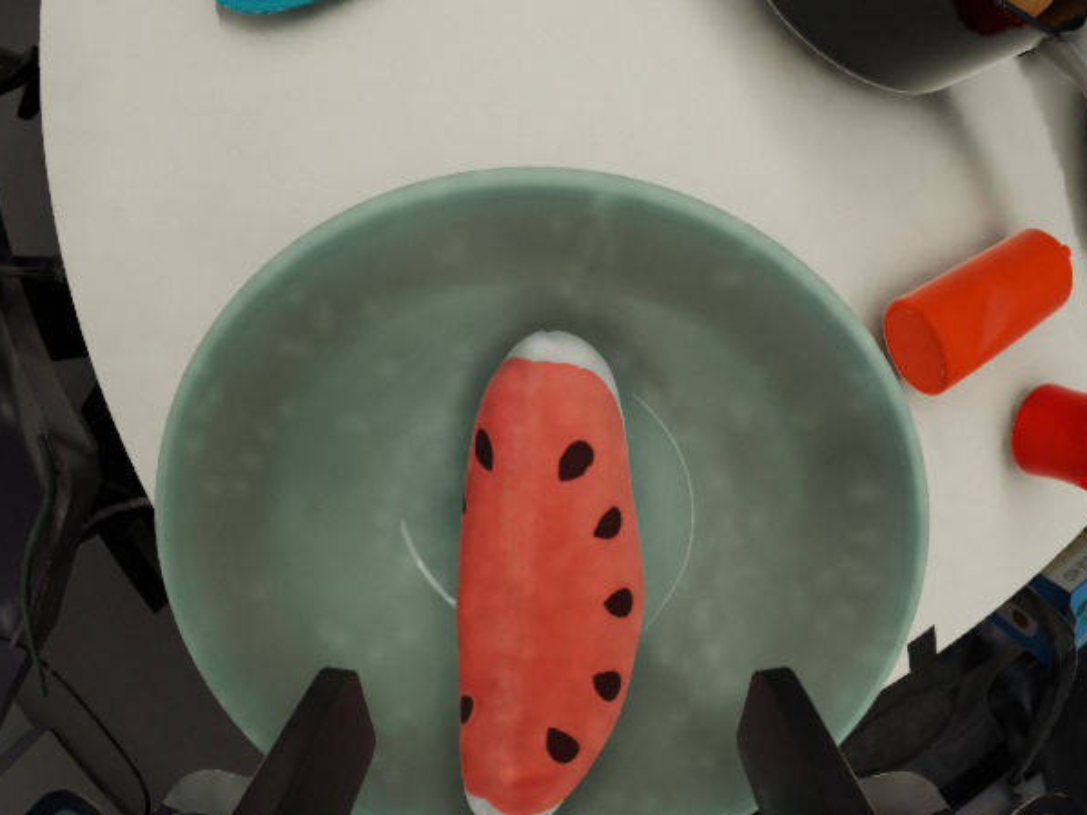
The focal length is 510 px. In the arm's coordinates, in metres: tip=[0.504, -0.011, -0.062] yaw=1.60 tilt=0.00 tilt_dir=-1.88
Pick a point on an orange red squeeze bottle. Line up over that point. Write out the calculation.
Orange red squeeze bottle: at (998, 296)
Spot straight below the gripper: (557, 605)
Offset right in the image ≈ 0.152 m
Offset up in the image ≈ 0.082 m
Image right, in the arm's axes = (cos(yaw), sin(yaw)) = (cos(1.60), sin(1.60)) = (-0.029, 1.000)
Image up, in the arm's axes = (-sin(yaw), cos(yaw)) = (-1.000, -0.029)
Move = offset right × image right + offset up × image up = 0.152 × (-0.029, 1.000) + 0.082 × (-1.000, -0.029) = (-0.086, 0.150) m
Target = tip + move = (0.504, -0.011) + (-0.086, 0.150) = (0.418, 0.139) m
Length of the move = √((-0.086)² + 0.150²) = 0.173 m
Lined up already (within 0.02 m)? 0.173 ≥ 0.02, so no
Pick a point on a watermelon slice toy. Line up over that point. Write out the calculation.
Watermelon slice toy: at (528, 696)
Spot straight below the gripper: (557, 605)
Offset right in the image ≈ -0.007 m
Offset up in the image ≈ -0.022 m
Image right, in the arm's axes = (cos(yaw), sin(yaw)) = (cos(1.60), sin(1.60)) = (-0.029, 1.000)
Image up, in the arm's axes = (-sin(yaw), cos(yaw)) = (-1.000, -0.029)
Move = offset right × image right + offset up × image up = -0.007 × (-0.029, 1.000) + (-0.022) × (-1.000, -0.029) = (0.022, -0.006) m
Target = tip + move = (0.504, -0.011) + (0.022, -0.006) = (0.526, -0.017) m
Length of the move = √(0.022² + (-0.006)²) = 0.023 m
Lined up already (within 0.02 m)? 0.023 ≥ 0.02, so no
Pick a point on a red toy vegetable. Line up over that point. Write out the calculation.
Red toy vegetable: at (1062, 438)
Spot straight below the gripper: (557, 605)
Offset right in the image ≈ 0.207 m
Offset up in the image ≈ 0.030 m
Image right, in the arm's axes = (cos(yaw), sin(yaw)) = (cos(1.60), sin(1.60)) = (-0.029, 1.000)
Image up, in the arm's axes = (-sin(yaw), cos(yaw)) = (-1.000, -0.029)
Move = offset right × image right + offset up × image up = 0.207 × (-0.029, 1.000) + 0.030 × (-1.000, -0.029) = (-0.036, 0.206) m
Target = tip + move = (0.504, -0.011) + (-0.036, 0.206) = (0.468, 0.195) m
Length of the move = √((-0.036)² + 0.206²) = 0.209 m
Lined up already (within 0.02 m)? 0.209 ≥ 0.02, so no
